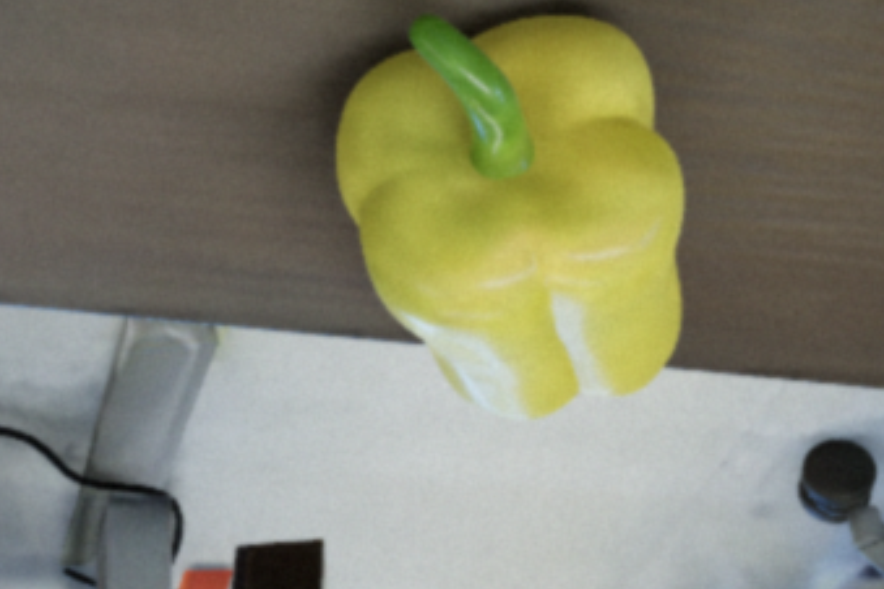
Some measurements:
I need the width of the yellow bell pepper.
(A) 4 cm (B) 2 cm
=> (A) 4 cm
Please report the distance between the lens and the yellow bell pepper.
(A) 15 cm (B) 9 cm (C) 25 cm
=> (C) 25 cm
